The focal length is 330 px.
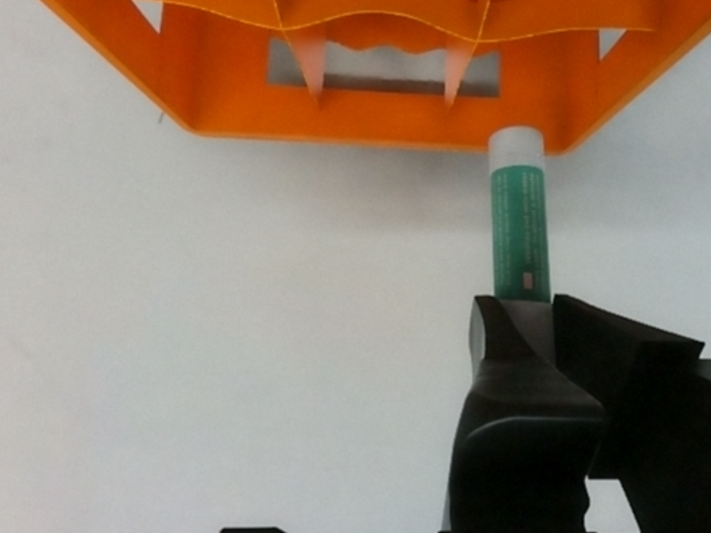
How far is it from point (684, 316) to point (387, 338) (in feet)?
0.611

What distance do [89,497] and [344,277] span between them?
0.179 m

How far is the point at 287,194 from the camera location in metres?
0.211

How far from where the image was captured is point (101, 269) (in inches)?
8.43

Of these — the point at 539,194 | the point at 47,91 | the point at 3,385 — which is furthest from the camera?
the point at 47,91

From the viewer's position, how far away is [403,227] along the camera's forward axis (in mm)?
202

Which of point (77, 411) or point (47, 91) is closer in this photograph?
point (77, 411)

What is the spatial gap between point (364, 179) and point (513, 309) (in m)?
0.133

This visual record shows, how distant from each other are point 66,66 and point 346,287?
0.732 ft

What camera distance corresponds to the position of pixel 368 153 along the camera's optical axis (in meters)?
0.210

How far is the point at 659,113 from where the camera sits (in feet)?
0.649

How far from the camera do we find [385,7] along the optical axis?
0.356 ft

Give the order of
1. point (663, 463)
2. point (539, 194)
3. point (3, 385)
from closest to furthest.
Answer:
point (663, 463)
point (539, 194)
point (3, 385)

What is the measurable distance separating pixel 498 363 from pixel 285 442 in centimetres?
16.3

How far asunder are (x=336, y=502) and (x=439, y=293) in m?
0.130

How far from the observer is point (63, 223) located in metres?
0.220

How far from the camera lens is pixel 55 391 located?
0.677ft

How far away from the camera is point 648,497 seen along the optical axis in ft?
0.223

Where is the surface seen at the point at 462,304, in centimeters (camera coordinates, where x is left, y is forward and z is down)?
(-6.7, 19.3, 2.2)

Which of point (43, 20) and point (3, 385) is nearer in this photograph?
point (3, 385)

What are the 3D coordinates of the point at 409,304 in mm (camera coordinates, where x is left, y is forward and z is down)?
(-36, 196, 22)

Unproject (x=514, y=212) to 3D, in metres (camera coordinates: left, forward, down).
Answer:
(-0.056, 0.107, -0.019)
